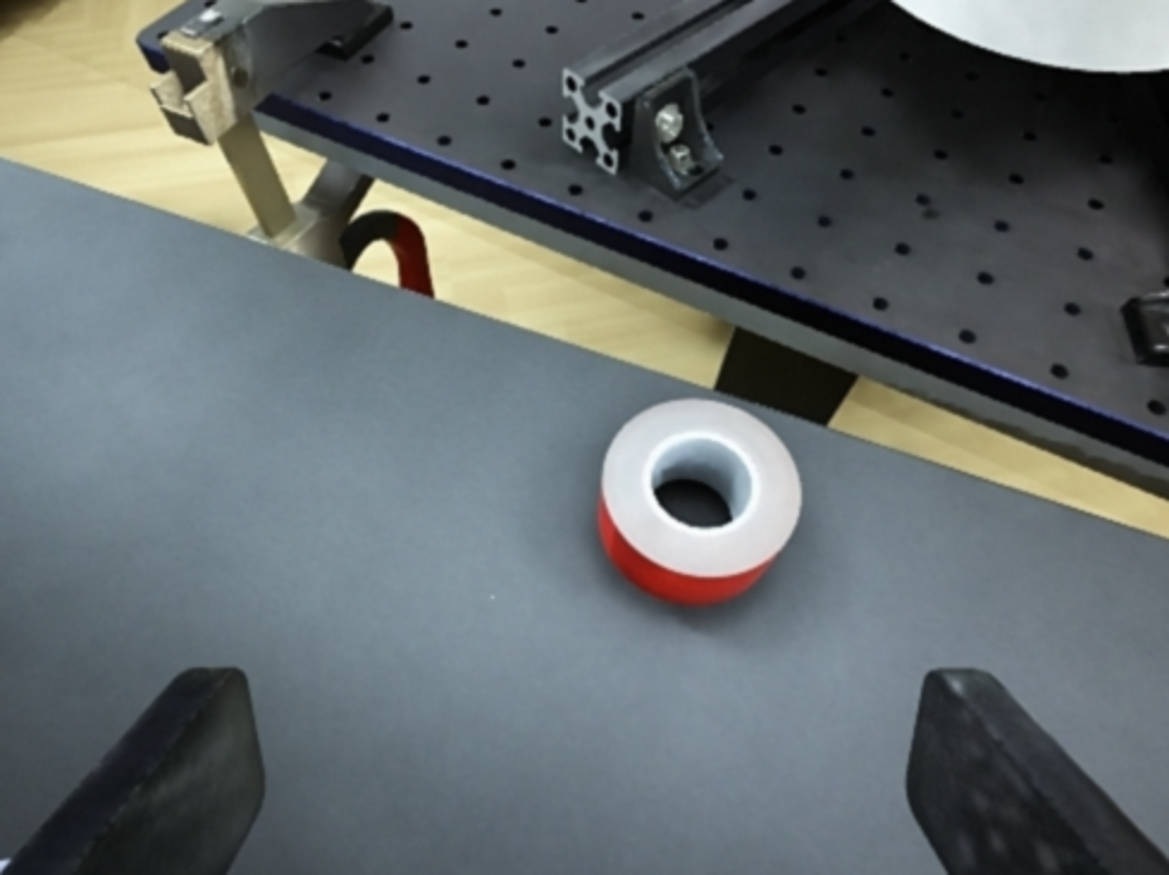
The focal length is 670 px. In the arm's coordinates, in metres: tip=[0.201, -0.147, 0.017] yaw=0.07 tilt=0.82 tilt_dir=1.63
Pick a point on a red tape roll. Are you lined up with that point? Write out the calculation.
Red tape roll: pixel (626, 511)
Where the gripper would land if lowered straight down: (579, 728)
Gap right in the picture ≈ 0.012 m
Gap up in the picture ≈ 0.049 m
Picture right, in the arm's axes = (cos(yaw), sin(yaw)) = (cos(0.07), sin(0.07)) = (0.998, 0.070)
Picture up, in the arm's axes = (-sin(yaw), cos(yaw)) = (-0.070, 0.998)
Move = gap right × picture right + gap up × picture up = 0.012 × (0.998, 0.070) + 0.049 × (-0.070, 0.998) = (0.009, 0.050) m
Target = tip + move = (0.201, -0.147) + (0.009, 0.050) = (0.210, -0.097) m
Distance to move = √(0.009² + 0.050²) = 0.051 m
Lined up (within 0.02 m)? 0.051 ≥ 0.02, so no
